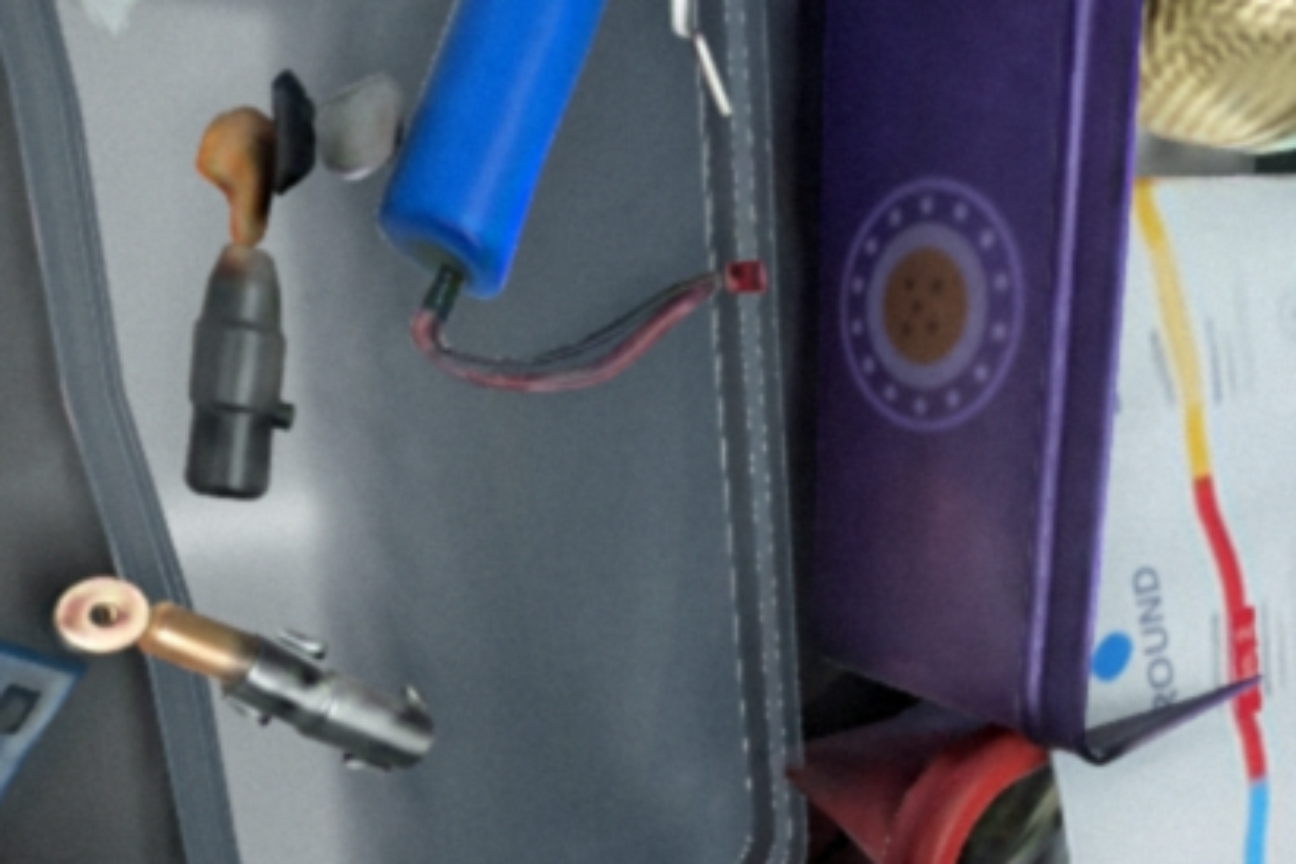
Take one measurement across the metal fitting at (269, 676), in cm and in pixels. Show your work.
Physical span ~ 4.9 cm
Edges: (57, 590), (431, 743)
Span in the image = sqrt((431 - 57)**2 + (743 - 590)**2) = 404 px
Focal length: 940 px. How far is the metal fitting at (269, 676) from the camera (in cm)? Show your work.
Depth = focal length * physical span / span in the image = 940 * 4.9 / 404 = 11.4 cm
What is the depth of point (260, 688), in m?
0.111
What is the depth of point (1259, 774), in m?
0.165
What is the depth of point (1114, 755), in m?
0.143
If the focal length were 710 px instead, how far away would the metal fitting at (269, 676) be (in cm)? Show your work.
Depth = focal length * physical span / span in the image = 710 * 4.9 / 404 = 8.6 cm
